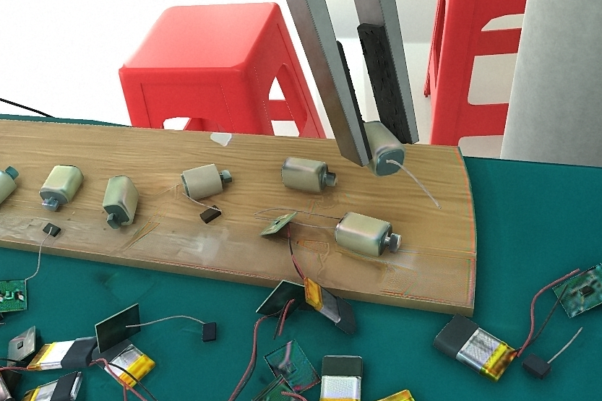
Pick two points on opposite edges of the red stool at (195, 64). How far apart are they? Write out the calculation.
True size ≈ 41.2 cm
Opposite edges: (123, 60), (302, 70)
Size in the image = √((302 − 123)² + (70 − 60)²) = 179 px
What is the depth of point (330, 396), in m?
0.242
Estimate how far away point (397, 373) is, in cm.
25.0
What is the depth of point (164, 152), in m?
0.373
